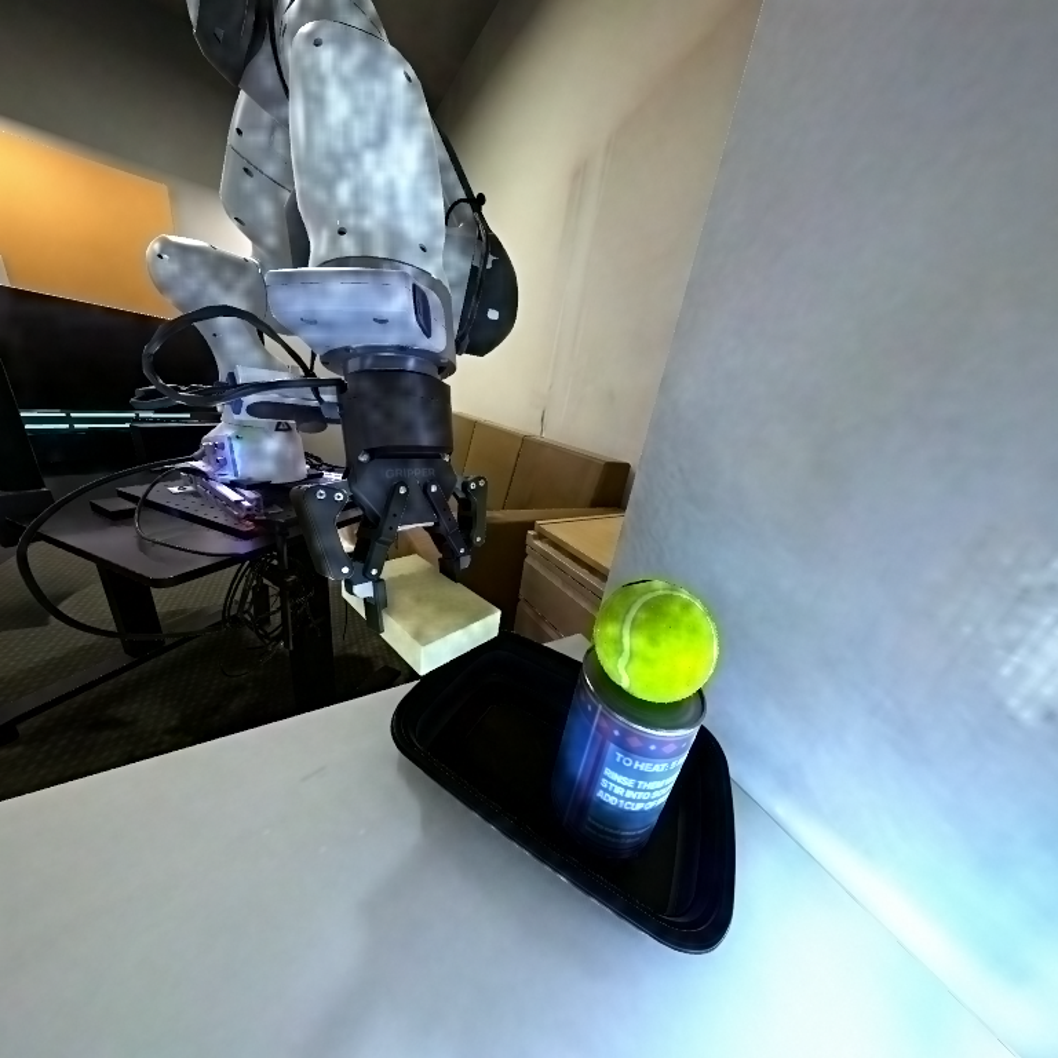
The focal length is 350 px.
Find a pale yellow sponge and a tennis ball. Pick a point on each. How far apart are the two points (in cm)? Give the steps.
Pale yellow sponge: at (451, 616), depth: about 24.1 cm
Tennis ball: at (672, 631), depth: about 17.3 cm
Difference in the image plane: about 12.5 cm
Depth difference = 24.1 - 17.3 = 6.8 cm
Straight-line distance = sqrt(difference in the image plane^2 + depth difference^2) = sqrt(12.5^2 + 6.8^2) = 14.2 cm
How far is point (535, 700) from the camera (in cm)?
32.6
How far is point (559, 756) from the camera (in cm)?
23.8
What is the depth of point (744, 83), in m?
0.248
